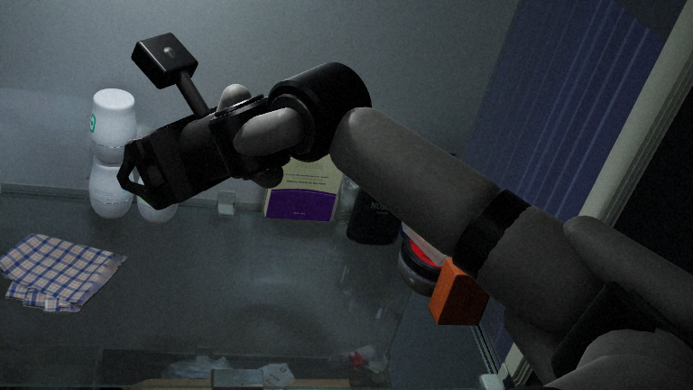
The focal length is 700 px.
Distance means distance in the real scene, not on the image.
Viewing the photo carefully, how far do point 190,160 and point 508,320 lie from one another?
12.11 inches

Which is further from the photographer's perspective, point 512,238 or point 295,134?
point 295,134

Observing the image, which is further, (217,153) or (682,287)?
(217,153)

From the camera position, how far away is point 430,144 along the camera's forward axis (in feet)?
1.610

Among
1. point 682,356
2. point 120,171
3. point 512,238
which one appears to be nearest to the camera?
point 682,356

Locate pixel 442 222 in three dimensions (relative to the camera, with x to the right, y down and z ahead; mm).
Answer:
(64, 18, 463)

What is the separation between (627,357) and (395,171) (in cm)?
20.3

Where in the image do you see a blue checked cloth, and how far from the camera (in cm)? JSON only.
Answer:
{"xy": [57, 288], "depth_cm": 76.9}

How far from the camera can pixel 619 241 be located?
421mm

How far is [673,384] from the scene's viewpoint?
0.998 ft

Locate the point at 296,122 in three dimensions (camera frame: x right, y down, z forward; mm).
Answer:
(-36, -52, 498)

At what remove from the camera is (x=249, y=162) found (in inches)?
20.91

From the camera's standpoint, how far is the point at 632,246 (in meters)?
0.416

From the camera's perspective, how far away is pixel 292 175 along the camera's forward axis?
928 millimetres

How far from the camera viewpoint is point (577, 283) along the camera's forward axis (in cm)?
42.7

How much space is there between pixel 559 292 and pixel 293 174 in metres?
0.544

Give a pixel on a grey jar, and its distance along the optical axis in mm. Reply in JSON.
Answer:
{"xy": [420, 283], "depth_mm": 877}

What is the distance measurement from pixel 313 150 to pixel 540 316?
19.7cm

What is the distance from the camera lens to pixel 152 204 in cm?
63.1
